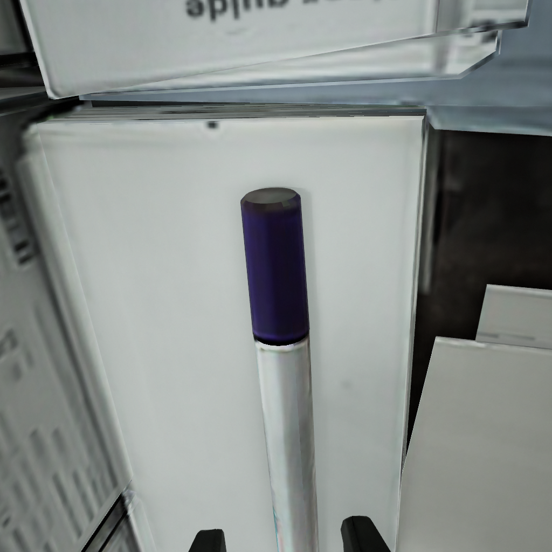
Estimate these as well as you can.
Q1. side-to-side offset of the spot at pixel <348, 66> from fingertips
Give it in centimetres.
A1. 1.3 cm to the right

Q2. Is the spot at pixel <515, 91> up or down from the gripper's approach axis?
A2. Up

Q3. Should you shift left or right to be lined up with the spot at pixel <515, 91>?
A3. Right

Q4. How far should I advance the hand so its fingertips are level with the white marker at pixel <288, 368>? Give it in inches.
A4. 1.0 in

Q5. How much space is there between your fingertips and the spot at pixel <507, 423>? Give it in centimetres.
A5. 6.5 cm

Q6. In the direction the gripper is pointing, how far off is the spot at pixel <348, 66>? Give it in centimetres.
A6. 3.5 cm

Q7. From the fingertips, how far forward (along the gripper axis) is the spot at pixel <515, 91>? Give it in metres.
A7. 0.030 m

